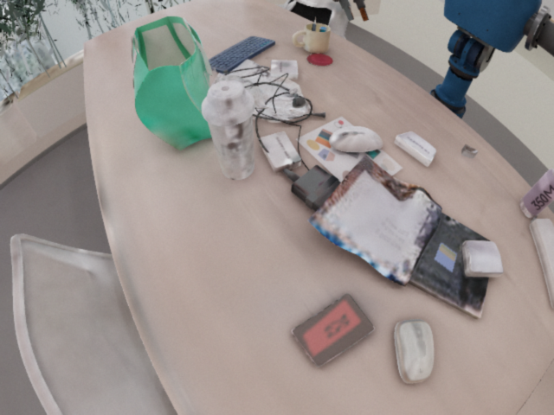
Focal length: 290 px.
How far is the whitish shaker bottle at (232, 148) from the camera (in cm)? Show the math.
Real span ≈ 7.2 cm
Edges: (216, 152), (253, 145)
Span in the image = sqrt((253 - 216)^2 + (152 - 145)^2) = 38 px
Distance = focal length * real span / span in the image = 290 * 7.2 / 38 = 54.9 cm
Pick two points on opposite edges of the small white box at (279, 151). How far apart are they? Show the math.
Real span ≈ 6.7 cm
Edges: (267, 158), (293, 145)
Span in the image = sqrt((293 - 267)^2 + (158 - 145)^2) = 29 px
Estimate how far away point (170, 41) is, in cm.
60.3
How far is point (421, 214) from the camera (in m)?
0.536
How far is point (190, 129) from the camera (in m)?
0.613
